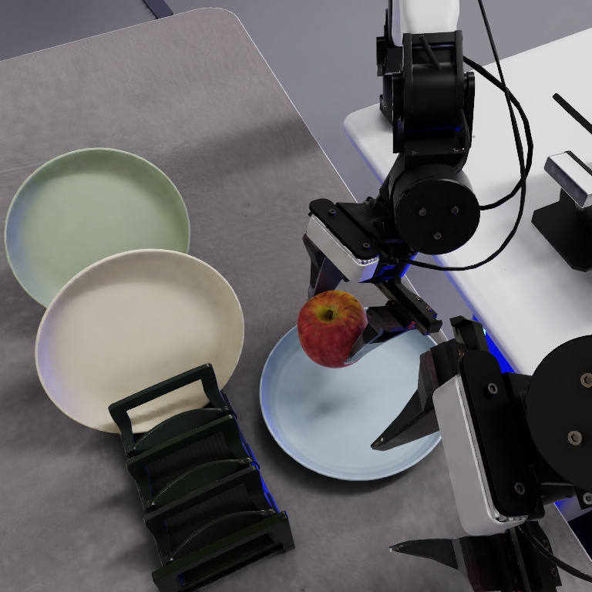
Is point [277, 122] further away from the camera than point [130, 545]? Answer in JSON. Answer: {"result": true}
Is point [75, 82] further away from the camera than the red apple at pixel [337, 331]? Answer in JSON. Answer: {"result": true}
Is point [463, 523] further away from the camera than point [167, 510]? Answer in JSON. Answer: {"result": false}
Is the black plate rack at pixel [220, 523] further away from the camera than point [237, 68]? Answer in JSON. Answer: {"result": false}
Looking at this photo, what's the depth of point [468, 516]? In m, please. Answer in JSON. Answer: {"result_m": 0.302}
